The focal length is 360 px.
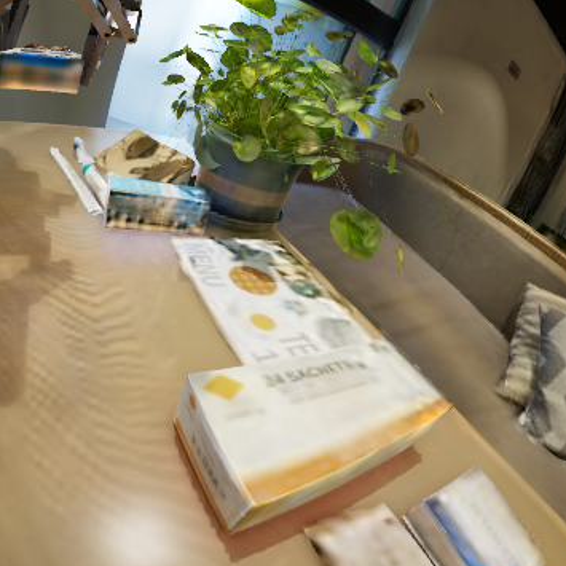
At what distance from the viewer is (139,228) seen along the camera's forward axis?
1.198 feet

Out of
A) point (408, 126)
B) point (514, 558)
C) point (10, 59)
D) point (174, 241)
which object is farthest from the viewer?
point (408, 126)

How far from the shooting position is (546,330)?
0.758 meters

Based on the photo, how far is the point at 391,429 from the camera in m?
0.183

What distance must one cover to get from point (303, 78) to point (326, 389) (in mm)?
345

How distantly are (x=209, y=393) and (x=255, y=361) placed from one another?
0.340ft

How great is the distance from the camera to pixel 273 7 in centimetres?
31.9

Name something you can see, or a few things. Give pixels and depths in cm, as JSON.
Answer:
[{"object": "flat white medicine box", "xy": [467, 509], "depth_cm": 17.7}, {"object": "green potted plant", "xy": [244, 182], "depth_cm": 41.3}]

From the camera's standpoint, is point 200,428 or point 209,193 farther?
point 209,193

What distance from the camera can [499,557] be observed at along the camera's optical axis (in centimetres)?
14.7

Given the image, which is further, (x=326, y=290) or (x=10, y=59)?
(x=326, y=290)

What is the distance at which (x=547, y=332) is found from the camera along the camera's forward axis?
752 millimetres

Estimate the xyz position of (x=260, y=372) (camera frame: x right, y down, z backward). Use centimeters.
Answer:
(-1.3, 4.9, -19.2)

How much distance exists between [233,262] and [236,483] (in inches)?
10.58

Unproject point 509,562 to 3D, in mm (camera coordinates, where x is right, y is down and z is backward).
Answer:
(139, 179, -144)

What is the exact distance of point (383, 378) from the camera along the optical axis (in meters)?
0.220

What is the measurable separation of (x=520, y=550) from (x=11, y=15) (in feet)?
1.937

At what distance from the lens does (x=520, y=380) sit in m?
0.744
